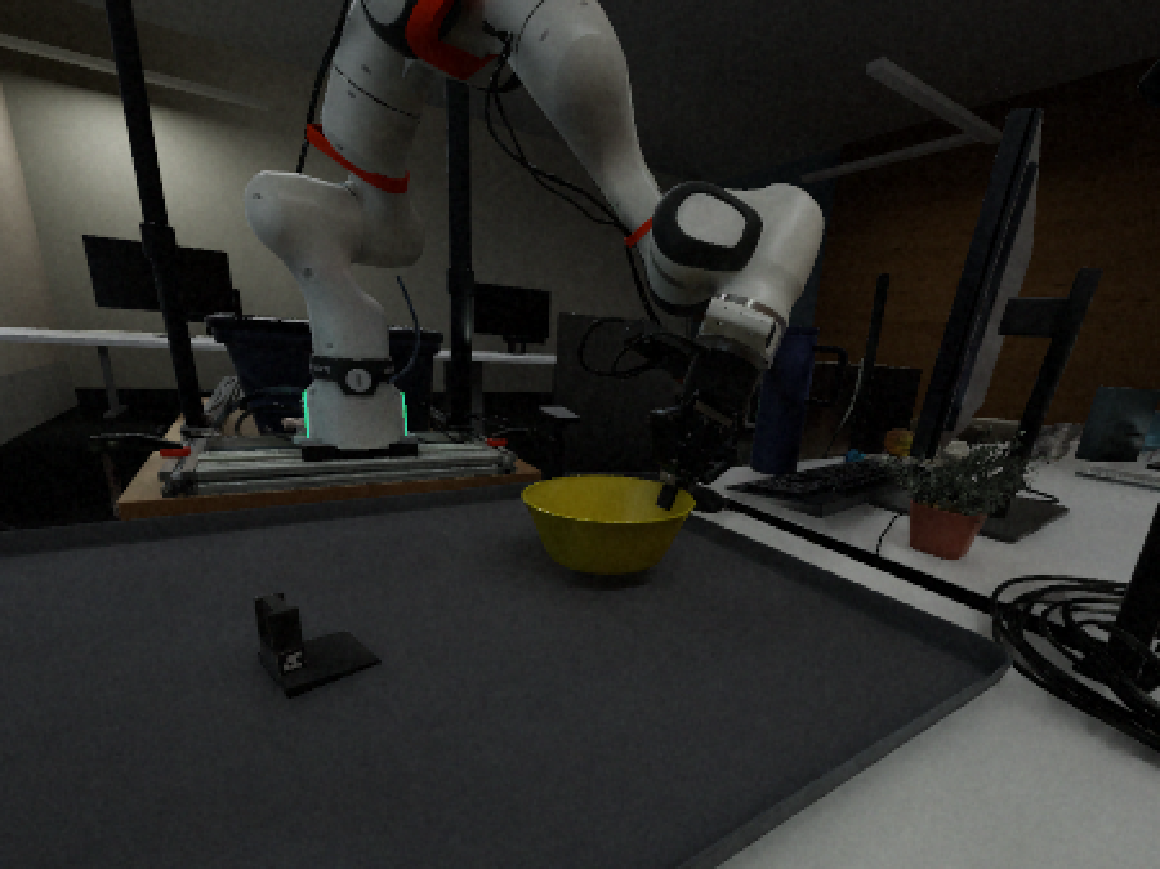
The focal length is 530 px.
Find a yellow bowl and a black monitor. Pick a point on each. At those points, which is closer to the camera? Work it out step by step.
Yellow bowl: pixel (586, 527), depth ~ 47.6 cm
Black monitor: pixel (965, 375), depth ~ 60.2 cm
Compare the depths: 47.6 < 60.2
Answer: yellow bowl
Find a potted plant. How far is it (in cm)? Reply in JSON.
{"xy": [957, 524], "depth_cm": 63.0}
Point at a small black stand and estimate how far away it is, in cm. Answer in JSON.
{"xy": [308, 671], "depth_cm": 36.6}
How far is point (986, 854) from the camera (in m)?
0.276
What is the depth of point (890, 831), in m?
0.286
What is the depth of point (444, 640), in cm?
42.6
